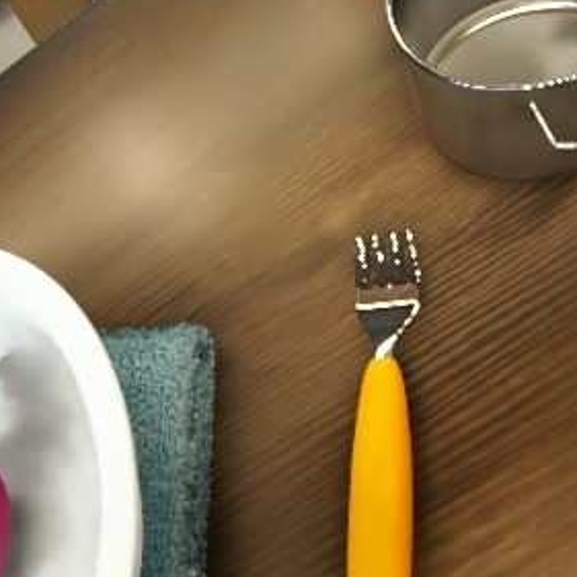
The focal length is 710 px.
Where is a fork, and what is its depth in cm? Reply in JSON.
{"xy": [382, 559], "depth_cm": 23.4}
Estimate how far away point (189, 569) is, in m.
0.251
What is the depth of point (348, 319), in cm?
28.9
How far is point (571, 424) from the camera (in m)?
0.245
